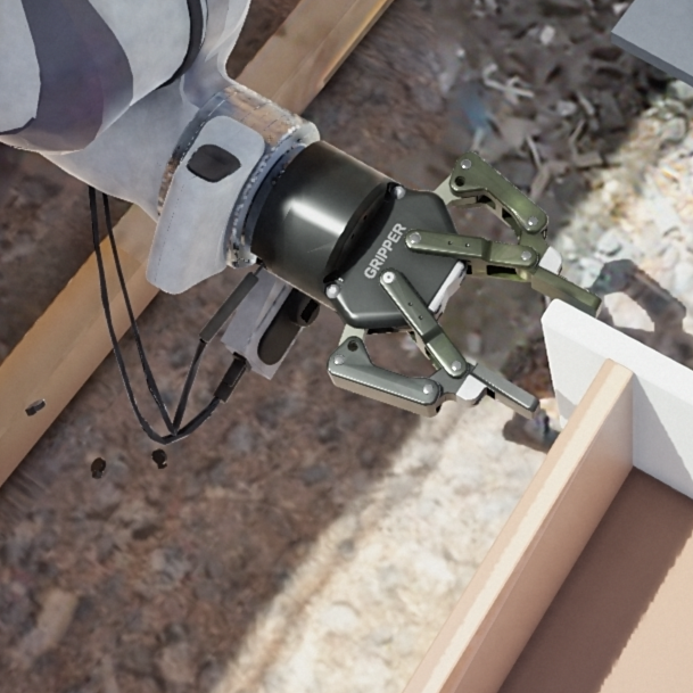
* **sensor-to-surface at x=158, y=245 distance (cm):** 73.2
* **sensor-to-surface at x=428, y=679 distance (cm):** 70.5
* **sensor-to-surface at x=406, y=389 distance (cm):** 74.5
